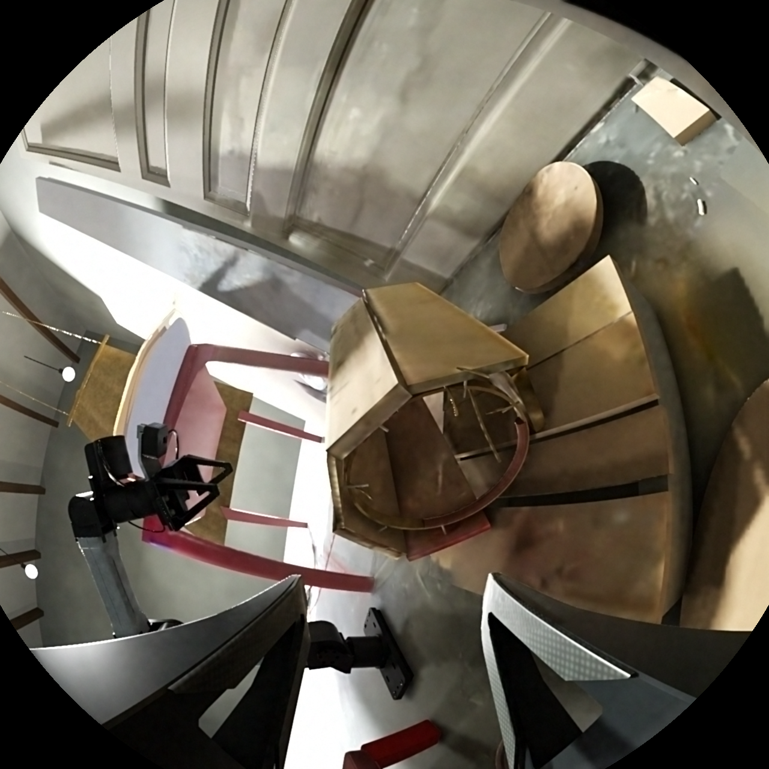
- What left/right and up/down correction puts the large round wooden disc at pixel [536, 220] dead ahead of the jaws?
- right: 178 mm, up: 239 mm
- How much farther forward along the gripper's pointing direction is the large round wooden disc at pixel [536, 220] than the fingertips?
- roughly 239 mm
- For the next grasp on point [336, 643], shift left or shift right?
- left
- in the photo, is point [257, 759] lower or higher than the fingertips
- lower
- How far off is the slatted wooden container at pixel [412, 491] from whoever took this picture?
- roughly 256 mm
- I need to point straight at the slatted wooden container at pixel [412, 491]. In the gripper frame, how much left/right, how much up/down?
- right: 22 mm, down: 45 mm
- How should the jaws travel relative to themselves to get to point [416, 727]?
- right: 40 mm, down: 411 mm, forward: 121 mm
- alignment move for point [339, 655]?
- left: 72 mm, down: 372 mm
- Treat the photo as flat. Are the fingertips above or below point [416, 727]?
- above
